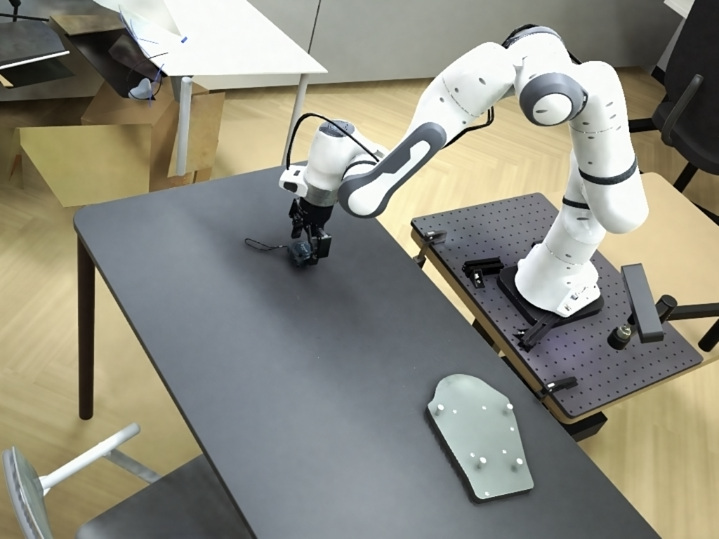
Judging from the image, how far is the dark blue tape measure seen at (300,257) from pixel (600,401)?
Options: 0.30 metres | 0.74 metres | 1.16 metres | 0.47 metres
0.74 metres
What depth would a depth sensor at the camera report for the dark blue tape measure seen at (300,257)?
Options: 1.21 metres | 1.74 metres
1.74 metres
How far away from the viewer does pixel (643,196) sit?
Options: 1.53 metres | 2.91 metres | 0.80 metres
1.53 metres
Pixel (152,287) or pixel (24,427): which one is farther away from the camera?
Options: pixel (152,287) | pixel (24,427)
pixel (24,427)
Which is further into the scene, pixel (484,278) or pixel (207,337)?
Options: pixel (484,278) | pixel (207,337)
pixel (484,278)
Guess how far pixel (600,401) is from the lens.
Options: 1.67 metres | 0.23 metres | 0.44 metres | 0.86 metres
1.67 metres
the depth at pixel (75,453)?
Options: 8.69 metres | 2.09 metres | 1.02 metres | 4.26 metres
2.09 metres
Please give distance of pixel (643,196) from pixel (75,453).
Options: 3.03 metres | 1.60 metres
1.60 metres
